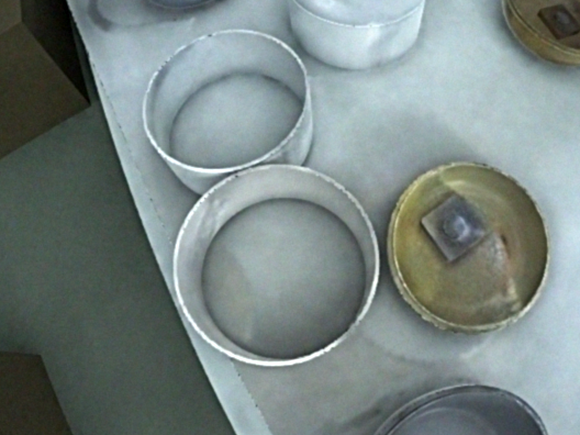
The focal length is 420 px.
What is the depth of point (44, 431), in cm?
53.1
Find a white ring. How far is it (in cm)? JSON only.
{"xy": [253, 183], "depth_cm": 33.1}
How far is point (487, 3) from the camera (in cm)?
43.4
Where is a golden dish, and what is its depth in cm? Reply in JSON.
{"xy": [457, 254], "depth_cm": 31.1}
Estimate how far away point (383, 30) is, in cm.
36.2
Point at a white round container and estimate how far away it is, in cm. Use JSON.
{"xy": [360, 49], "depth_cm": 38.6}
